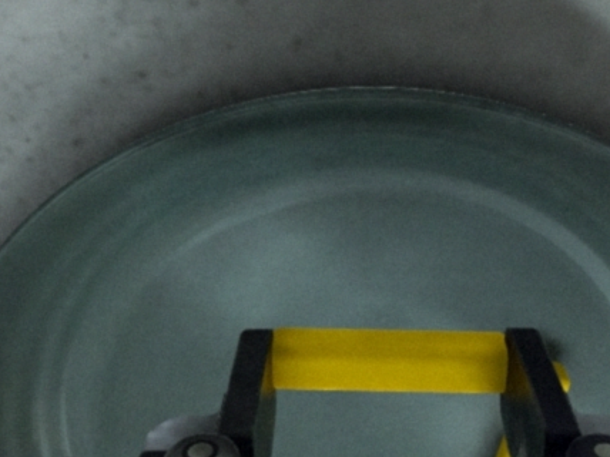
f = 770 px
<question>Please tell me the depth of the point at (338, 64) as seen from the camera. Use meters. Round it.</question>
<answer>The point at (338, 64) sits about 0.21 m away.</answer>
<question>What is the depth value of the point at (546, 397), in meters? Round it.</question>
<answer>It's about 0.13 m away.</answer>
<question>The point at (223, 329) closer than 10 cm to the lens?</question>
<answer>nope</answer>
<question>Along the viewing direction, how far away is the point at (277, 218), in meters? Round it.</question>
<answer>It's 0.22 m away.</answer>
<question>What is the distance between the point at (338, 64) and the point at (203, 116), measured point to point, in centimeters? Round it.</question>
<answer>roughly 5 cm</answer>
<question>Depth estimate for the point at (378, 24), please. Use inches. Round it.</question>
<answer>It's 8 in away.</answer>
